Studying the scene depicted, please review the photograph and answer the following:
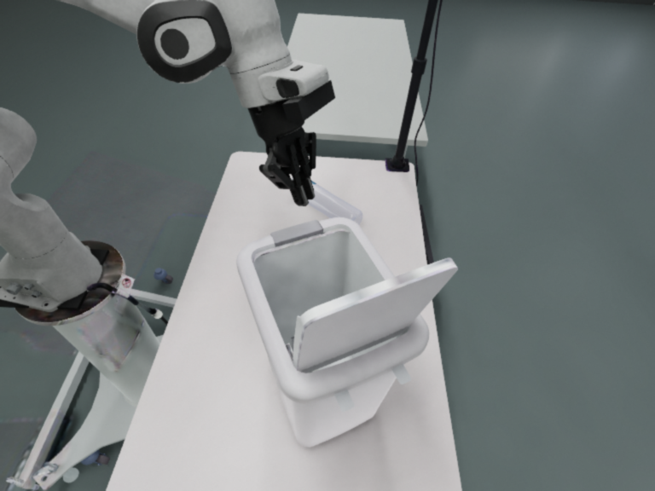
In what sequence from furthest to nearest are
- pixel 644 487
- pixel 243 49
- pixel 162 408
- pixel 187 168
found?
1. pixel 187 168
2. pixel 644 487
3. pixel 162 408
4. pixel 243 49

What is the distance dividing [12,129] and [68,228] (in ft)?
5.172

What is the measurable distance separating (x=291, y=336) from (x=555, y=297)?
5.260 feet

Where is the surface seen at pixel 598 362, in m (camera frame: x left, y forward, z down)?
(-1.164, 1.604, 0.504)

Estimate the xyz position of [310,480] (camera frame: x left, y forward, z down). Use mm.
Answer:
(29, 642, 404)

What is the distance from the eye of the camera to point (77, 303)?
2.760ft

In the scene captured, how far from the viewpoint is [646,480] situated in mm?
1321

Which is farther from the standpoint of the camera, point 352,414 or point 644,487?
point 644,487

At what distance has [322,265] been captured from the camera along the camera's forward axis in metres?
0.628

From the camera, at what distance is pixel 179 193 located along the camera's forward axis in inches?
86.64

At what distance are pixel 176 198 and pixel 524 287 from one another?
1.946 m

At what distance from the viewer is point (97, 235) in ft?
6.454

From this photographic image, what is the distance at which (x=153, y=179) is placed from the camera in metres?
2.277

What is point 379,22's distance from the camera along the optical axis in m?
2.069

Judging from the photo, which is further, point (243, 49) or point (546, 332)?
point (546, 332)

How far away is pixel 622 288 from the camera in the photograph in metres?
1.868

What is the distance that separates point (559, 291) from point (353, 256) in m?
1.676
